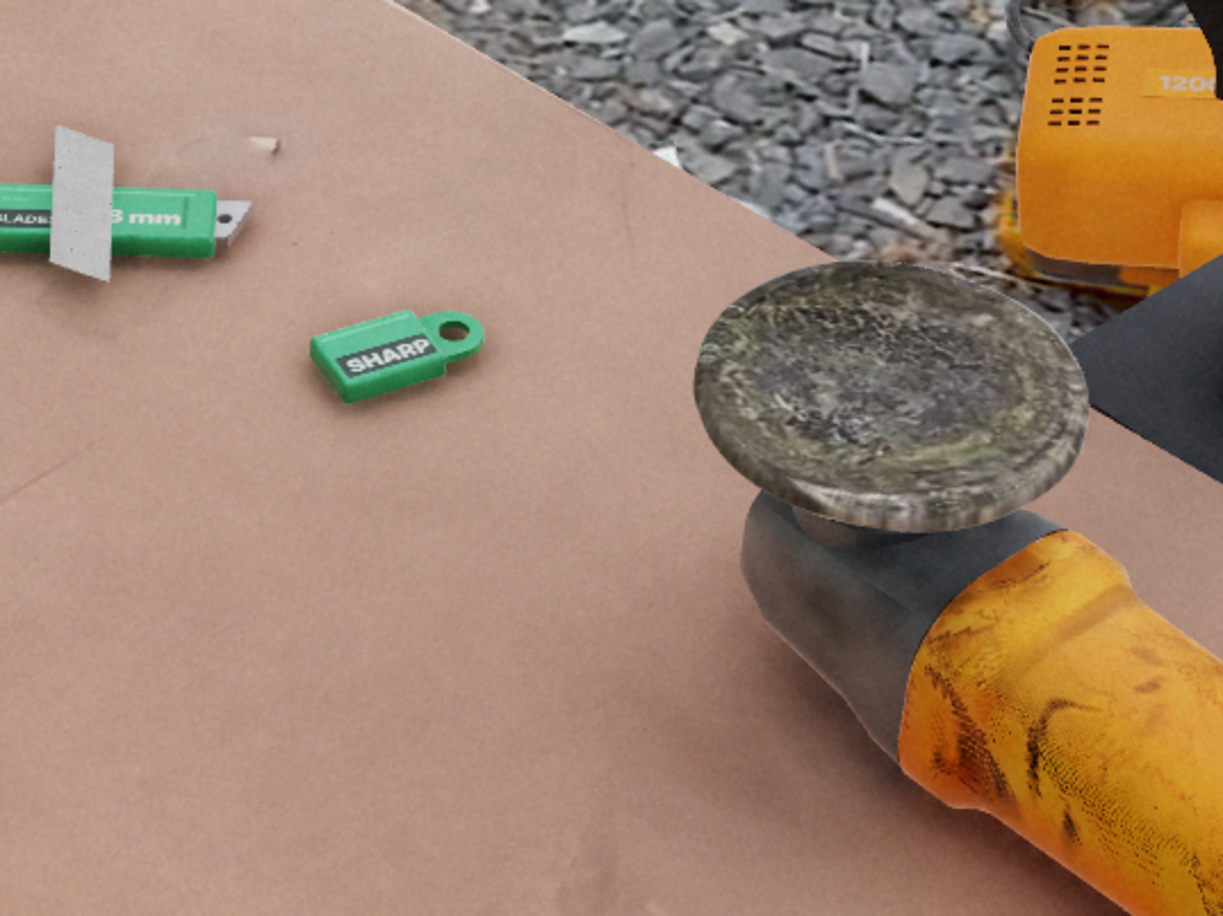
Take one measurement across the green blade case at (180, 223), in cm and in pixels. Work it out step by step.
Physical size ~ 4.1 cm
Edge pixels: (112, 221), (245, 225)
Apparent size = sqrt((245 - 112)**2 + (225 - 221)**2) = 133 px
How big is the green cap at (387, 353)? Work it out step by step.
Physical size ~ 5.2 cm
Edge pixels: (321, 373), (482, 326)
Apparent size = sqrt((482 - 321)**2 + (373 - 326)**2) = 168 px
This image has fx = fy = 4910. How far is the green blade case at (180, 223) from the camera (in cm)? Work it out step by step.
Depth = focal length * physical size / apparent size = 4910 * 4.1 / 133 = 151.4 cm
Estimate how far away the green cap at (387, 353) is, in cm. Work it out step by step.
Depth = focal length * physical size / apparent size = 4910 * 5.2 / 168 = 152.0 cm
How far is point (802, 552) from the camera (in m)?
1.303
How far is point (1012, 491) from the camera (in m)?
1.255
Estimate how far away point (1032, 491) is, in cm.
125.7
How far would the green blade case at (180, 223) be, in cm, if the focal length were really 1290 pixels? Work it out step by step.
Depth = focal length * physical size / apparent size = 1290 * 4.1 / 133 = 39.8 cm
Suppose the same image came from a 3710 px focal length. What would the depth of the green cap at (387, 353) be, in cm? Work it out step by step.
Depth = focal length * physical size / apparent size = 3710 * 5.2 / 168 = 114.8 cm
